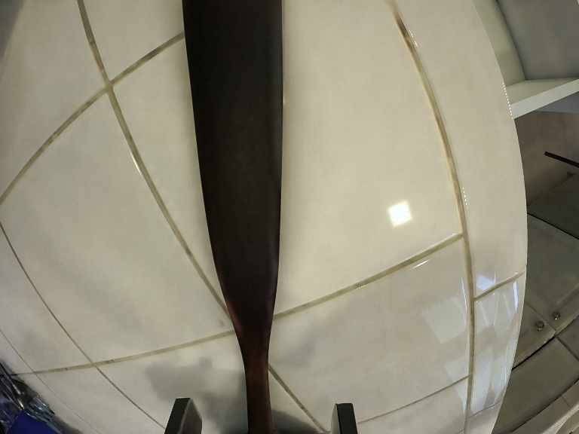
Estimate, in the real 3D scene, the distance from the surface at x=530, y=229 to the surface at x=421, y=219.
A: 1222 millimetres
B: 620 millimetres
A

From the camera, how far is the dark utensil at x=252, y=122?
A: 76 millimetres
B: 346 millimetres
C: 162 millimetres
A

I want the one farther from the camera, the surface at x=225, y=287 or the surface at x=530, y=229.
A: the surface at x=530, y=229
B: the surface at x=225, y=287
A

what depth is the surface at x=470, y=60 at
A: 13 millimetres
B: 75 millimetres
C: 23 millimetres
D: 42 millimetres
B

